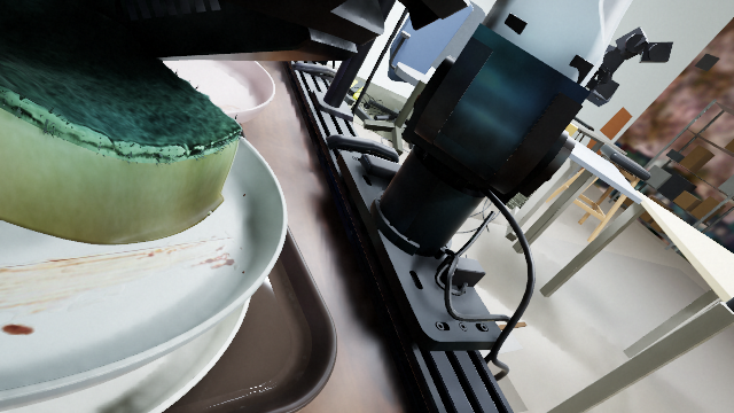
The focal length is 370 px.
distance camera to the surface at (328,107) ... 46.1 centimeters
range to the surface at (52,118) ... 6.3 centimeters
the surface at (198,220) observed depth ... 9.8 centimeters
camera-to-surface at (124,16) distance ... 10.5 centimeters
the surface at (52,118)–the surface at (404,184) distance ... 21.1 centimeters
